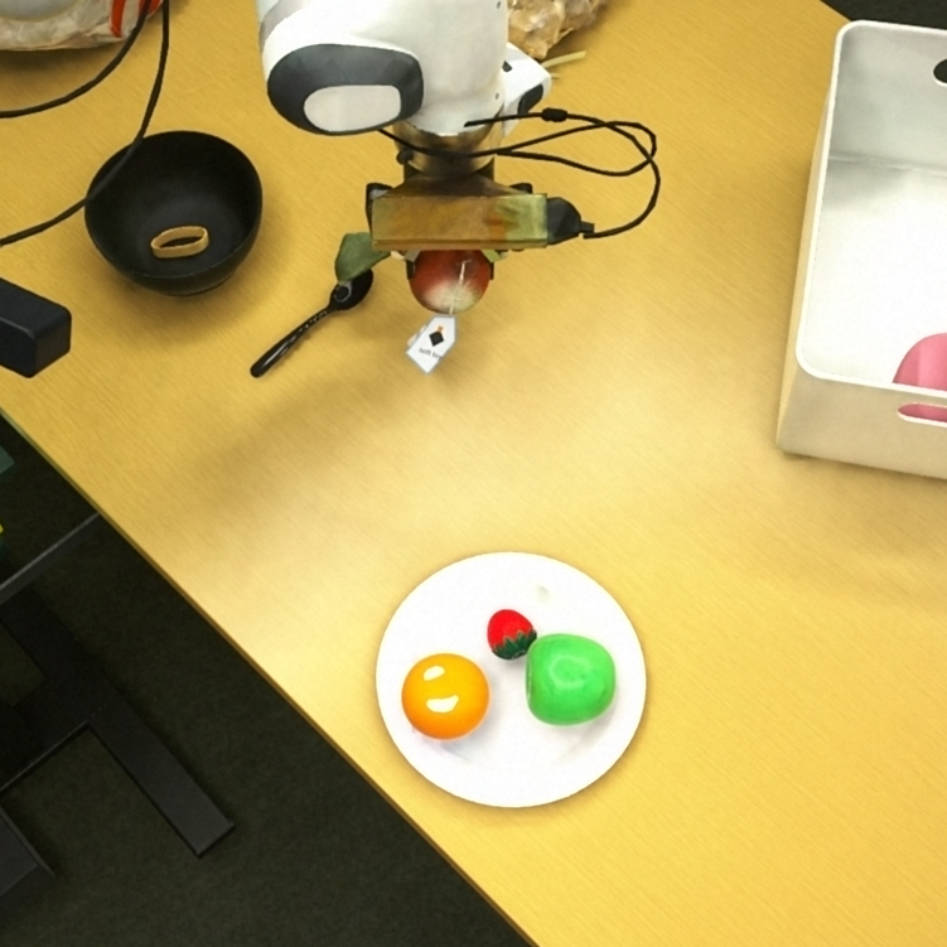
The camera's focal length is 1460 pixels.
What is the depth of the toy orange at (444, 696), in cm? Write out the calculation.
Physical size ≈ 7.4 cm
Edges: (400, 696), (490, 696)
Size in pixels = 490 − 400 = 90 px
Depth = focal length × physical size ÷ size in pixels = 1460 × 7.4 ÷ 90 = 120.0 cm
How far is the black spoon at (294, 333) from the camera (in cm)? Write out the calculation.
Physical size ≈ 14.8 cm
Edges: (251, 366), (373, 274)
Size in pixels = √((373 − 251)² + (366 − 274)²) = 153 px
Depth = focal length × physical size ÷ size in pixels = 1460 × 14.8 ÷ 153 = 141.2 cm
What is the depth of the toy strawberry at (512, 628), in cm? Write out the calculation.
Physical size ≈ 4.2 cm
Edges: (495, 655), (522, 614)
Size in pixels = √((522 − 495)² + (655 − 614)²) = 49 px
Depth = focal length × physical size ÷ size in pixels = 1460 × 4.2 ÷ 49 = 125.1 cm
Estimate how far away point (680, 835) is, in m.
1.193
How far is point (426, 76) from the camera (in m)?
1.036
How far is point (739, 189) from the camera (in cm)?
143.1
